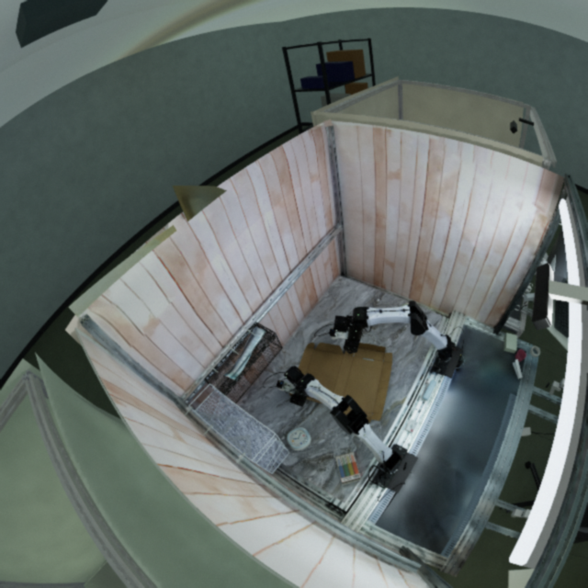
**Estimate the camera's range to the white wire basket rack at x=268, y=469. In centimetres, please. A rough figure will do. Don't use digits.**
ninety-seven centimetres

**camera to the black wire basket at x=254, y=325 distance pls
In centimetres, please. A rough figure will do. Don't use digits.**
one hundred twenty-one centimetres

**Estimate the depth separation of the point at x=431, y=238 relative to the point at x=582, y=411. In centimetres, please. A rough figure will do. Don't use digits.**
one hundred one centimetres

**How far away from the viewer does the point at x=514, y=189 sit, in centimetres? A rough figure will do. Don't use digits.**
eighty-four centimetres

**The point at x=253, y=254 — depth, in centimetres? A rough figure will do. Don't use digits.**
one hundred thirteen centimetres

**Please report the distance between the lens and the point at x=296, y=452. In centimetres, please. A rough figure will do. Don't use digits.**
one hundred sixteen centimetres

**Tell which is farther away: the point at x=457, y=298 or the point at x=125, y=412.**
the point at x=457, y=298

